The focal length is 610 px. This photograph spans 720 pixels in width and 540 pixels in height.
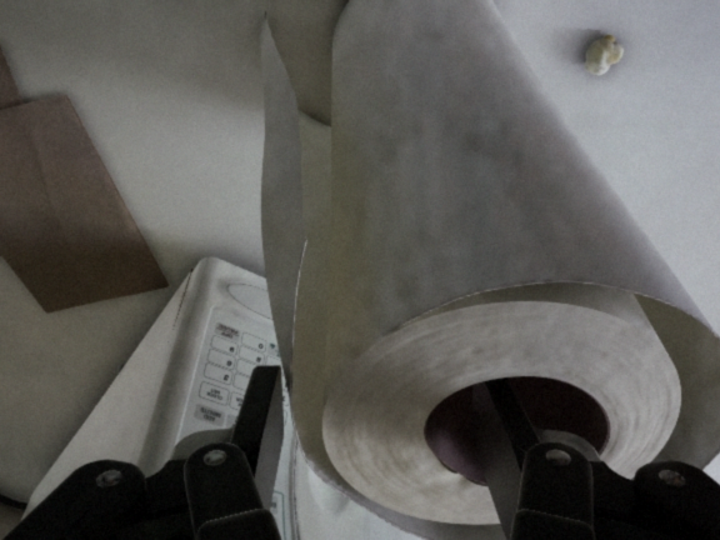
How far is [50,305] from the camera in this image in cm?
48.8

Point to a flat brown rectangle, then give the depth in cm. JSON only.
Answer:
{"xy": [59, 224], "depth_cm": 43.8}

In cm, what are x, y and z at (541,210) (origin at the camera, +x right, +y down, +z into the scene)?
(4.2, -1.4, 14.3)

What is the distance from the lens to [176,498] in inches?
4.50

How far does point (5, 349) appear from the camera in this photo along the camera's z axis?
1.712 feet

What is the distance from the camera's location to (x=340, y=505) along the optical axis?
345mm

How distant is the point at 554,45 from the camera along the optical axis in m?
0.37

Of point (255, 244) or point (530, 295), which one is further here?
point (255, 244)

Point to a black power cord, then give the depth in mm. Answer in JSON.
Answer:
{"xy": [21, 505], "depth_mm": 652}

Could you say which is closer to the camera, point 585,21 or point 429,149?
point 429,149

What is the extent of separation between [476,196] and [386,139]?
0.06 m

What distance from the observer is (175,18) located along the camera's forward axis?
0.36m

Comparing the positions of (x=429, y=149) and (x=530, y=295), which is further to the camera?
(x=429, y=149)

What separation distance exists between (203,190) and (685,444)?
1.128ft

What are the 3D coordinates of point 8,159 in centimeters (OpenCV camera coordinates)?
(-23.5, -7.4, 40.6)

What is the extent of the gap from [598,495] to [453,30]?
0.19 meters

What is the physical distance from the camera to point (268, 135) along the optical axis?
21.5cm

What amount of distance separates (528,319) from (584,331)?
0.042ft

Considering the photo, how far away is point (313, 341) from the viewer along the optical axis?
8.16 inches
